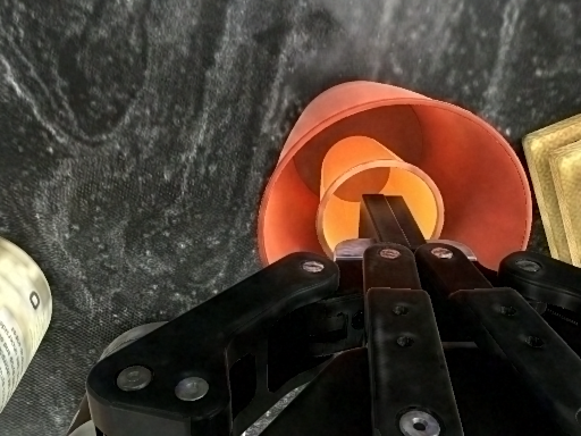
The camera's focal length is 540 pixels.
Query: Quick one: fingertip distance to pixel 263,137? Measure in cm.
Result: 7.2
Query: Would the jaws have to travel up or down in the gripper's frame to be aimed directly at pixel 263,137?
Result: up
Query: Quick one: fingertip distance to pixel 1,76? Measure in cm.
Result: 15.6
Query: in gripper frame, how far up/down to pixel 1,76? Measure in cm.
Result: 3.6 up
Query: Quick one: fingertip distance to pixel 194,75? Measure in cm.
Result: 9.5
